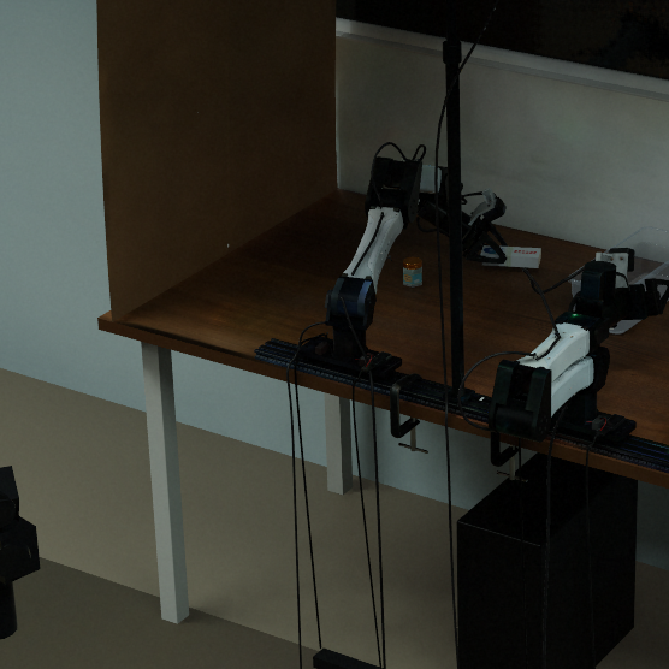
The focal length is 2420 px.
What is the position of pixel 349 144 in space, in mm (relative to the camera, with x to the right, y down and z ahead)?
(34, -425, 5435)

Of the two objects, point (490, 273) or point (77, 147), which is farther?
point (77, 147)

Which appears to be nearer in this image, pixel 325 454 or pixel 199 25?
pixel 199 25

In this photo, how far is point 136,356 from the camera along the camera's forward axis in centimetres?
608.9

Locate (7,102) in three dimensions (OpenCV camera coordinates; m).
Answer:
(-0.809, -0.574, 6.008)

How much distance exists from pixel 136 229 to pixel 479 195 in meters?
0.818

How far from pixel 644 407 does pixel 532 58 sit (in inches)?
37.56

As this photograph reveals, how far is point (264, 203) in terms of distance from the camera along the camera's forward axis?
5263 millimetres

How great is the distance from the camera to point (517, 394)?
4.126 meters

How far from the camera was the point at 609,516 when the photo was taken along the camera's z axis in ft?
16.167

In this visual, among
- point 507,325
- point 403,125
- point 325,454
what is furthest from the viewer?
point 325,454

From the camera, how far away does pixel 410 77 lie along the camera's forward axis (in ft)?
17.278

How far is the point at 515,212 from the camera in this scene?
524.3 centimetres

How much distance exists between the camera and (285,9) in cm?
514.5

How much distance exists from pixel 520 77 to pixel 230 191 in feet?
2.158

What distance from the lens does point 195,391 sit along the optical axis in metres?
6.016

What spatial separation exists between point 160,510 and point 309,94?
969 millimetres
